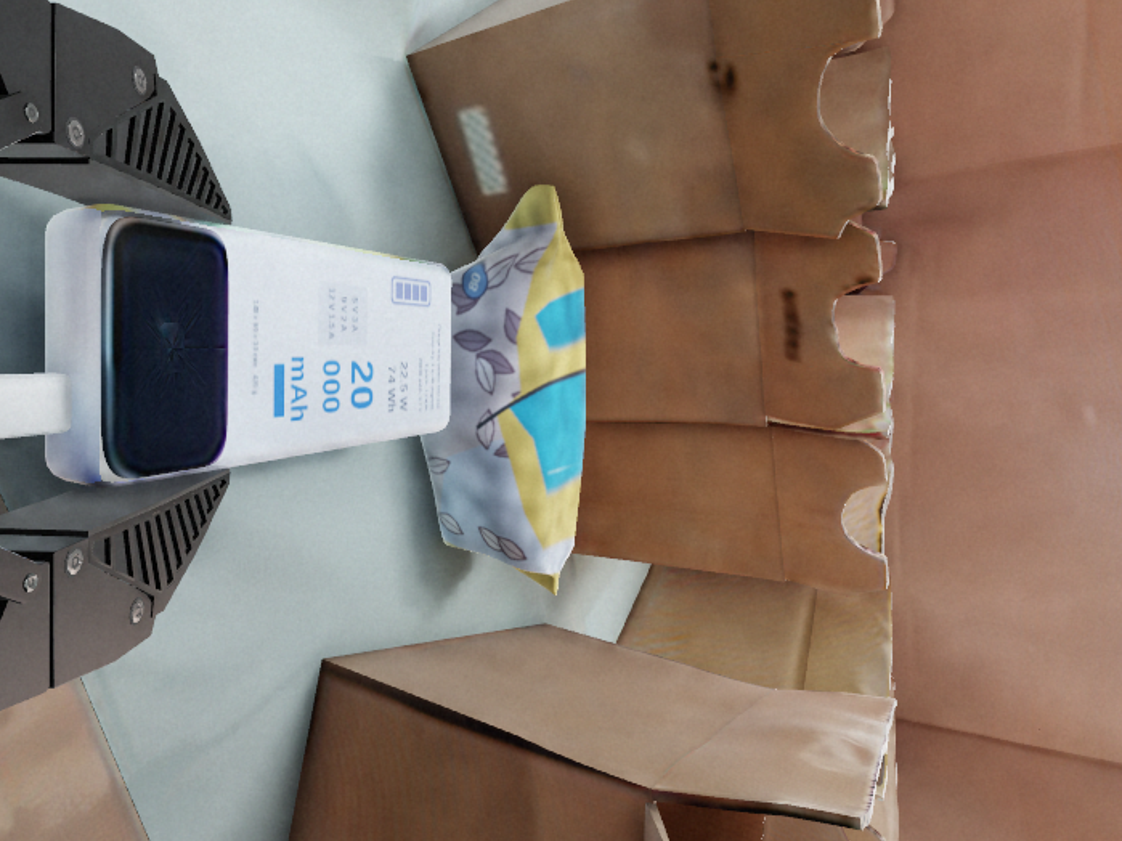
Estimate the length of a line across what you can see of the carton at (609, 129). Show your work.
Real span ≈ 19.2 cm
Edges: (454, 189), (882, 26)
Span in the image = √((882 − 454)² + (189 − 26)²) = 458 px
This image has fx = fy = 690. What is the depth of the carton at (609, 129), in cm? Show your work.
Depth = focal length × real span / span in the image = 690 × 19.2 / 458 = 28.9 cm
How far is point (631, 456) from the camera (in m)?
0.426
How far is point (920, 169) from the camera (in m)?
0.474
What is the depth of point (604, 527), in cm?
45.7
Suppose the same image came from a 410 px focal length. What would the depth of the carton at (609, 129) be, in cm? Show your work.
Depth = focal length × real span / span in the image = 410 × 19.2 / 458 = 17.2 cm
